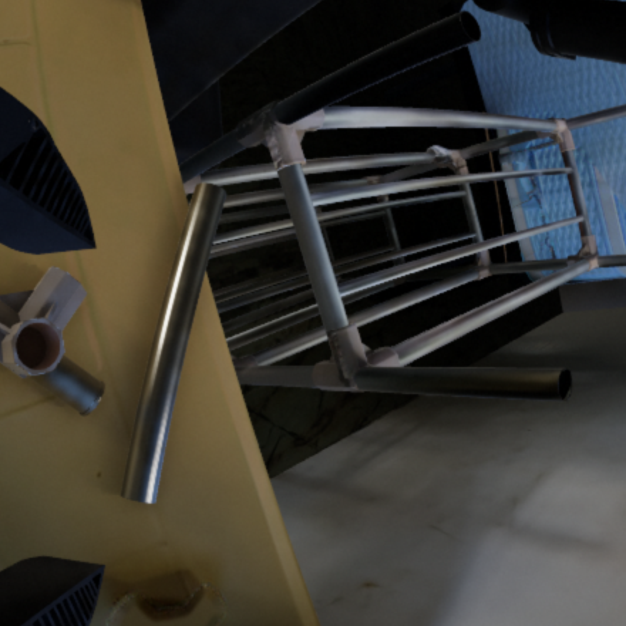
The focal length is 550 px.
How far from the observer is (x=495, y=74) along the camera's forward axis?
3.436 feet

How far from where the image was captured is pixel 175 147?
925mm

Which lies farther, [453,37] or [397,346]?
[397,346]

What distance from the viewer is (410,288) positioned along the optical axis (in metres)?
1.459

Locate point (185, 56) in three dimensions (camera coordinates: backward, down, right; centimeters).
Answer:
(-64.6, -33.5, -16.6)

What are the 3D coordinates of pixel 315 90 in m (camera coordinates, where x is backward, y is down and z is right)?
(-0.387, -0.167, 0.000)

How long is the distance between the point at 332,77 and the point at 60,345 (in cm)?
26.3

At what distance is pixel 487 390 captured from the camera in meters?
0.347

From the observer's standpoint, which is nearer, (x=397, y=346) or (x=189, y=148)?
(x=397, y=346)

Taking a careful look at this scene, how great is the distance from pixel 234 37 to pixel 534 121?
0.454 metres

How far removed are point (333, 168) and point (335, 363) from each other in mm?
413

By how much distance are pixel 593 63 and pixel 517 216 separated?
0.368m

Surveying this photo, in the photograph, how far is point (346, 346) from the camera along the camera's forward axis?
1.471 feet

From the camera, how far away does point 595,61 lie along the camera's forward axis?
0.882 metres

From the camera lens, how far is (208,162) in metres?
0.524

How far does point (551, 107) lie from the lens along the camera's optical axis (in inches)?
38.43

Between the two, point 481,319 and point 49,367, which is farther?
point 481,319
